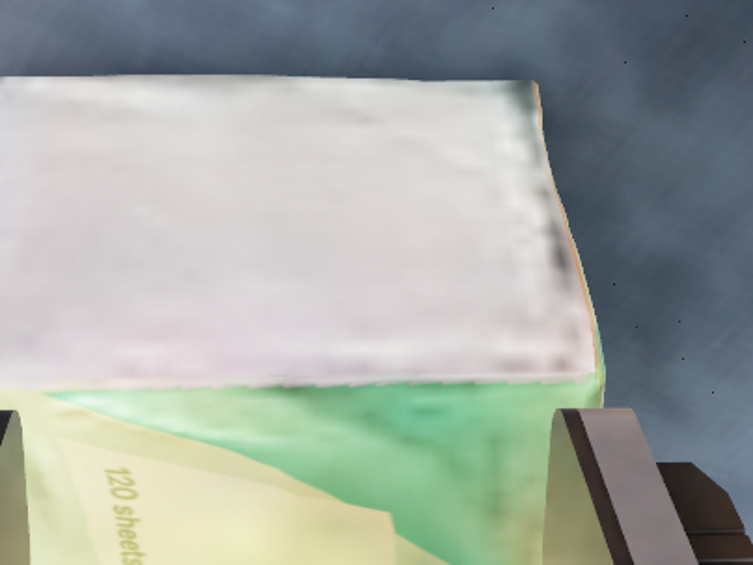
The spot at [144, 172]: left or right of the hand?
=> left
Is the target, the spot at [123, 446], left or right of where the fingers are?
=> left
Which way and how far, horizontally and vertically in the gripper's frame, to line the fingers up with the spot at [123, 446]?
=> left 23 mm / down 35 mm
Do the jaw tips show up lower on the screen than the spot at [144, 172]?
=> yes
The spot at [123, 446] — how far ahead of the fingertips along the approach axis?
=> roughly 68 mm
